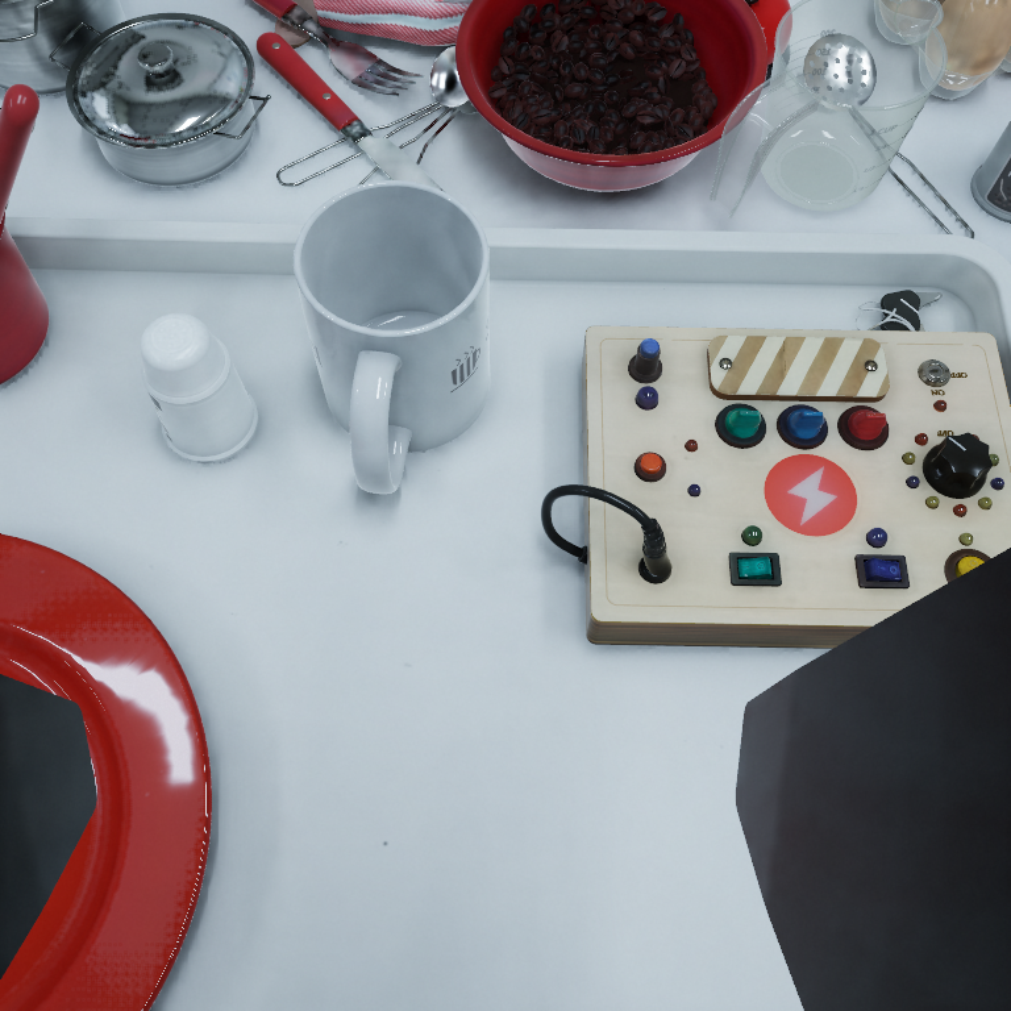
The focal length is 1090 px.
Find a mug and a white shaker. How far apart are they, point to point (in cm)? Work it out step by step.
Mug: at (410, 253), depth ≈ 50.9 cm
White shaker: at (208, 404), depth ≈ 48.1 cm
Gap in the image plane ≈ 11.3 cm
Depth gap = 50.9 - 48.1 = 2.8 cm
Straight-line distance = √(gap in the image plane² + depth gap²) = √(11.3² + 2.8²) = 11.6 cm
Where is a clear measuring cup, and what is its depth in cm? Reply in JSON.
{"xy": [781, 130], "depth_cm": 51.5}
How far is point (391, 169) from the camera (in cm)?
60.0
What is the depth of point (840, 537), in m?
0.469
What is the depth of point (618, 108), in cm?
60.3
